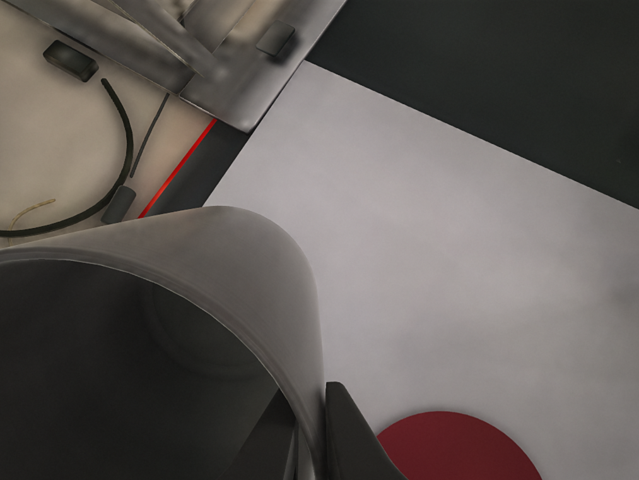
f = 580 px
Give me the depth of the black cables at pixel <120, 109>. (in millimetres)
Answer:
325 mm
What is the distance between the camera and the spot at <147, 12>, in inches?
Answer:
12.8 in
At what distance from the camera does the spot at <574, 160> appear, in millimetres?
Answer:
303 mm
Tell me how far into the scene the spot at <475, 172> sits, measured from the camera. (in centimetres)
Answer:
30.2 cm
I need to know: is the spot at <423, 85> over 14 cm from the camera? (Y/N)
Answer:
Y
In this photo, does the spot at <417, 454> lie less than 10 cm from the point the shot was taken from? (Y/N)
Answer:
N
